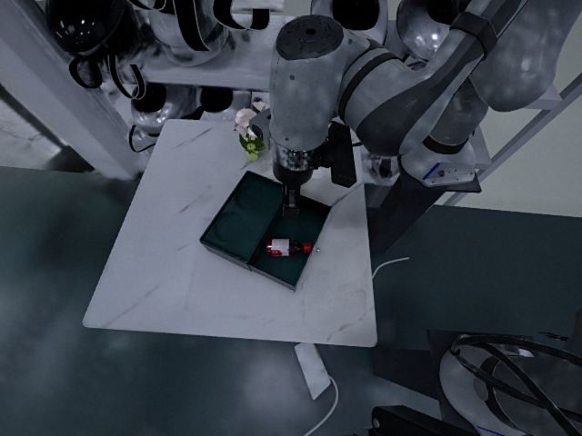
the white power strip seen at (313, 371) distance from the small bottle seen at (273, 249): 0.813 metres
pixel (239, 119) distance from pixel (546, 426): 0.811 metres
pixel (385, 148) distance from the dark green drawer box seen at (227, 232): 0.444 metres
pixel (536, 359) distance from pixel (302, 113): 0.496 metres
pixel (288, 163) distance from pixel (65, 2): 1.291 metres
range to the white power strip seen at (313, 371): 1.130 metres
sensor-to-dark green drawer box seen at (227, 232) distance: 0.627 metres
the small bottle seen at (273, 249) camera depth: 0.632 metres
